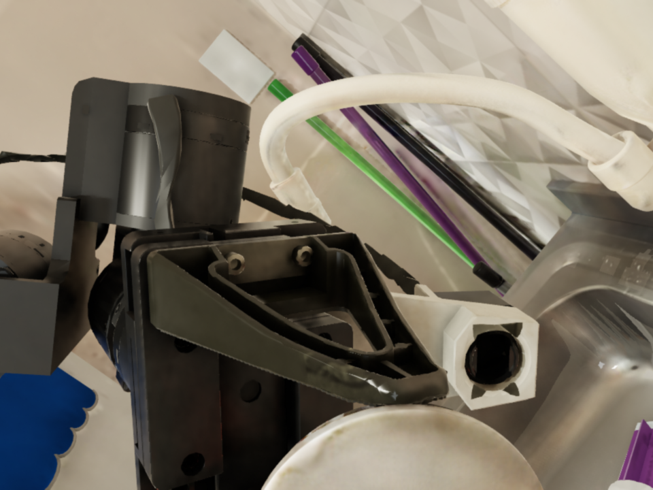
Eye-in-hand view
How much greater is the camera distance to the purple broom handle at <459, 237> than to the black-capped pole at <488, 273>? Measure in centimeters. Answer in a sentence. How much farther the purple broom handle at <459, 237> is than the black-capped pole at <488, 273> from the camera: 13.8 centimeters.
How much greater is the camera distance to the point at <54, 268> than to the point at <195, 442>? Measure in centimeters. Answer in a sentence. How much farther the point at <54, 268> is than the point at <195, 442> from the camera: 6.4 centimeters.
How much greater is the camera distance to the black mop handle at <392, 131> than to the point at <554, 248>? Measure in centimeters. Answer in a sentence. How much farther the black mop handle at <392, 131> is than the point at <554, 248> from the camera: 23.8 centimeters.
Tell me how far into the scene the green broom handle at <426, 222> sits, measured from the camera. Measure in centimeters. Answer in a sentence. From where the picture was taken, the green broom handle at <426, 222> is about 110.7 centimeters away.
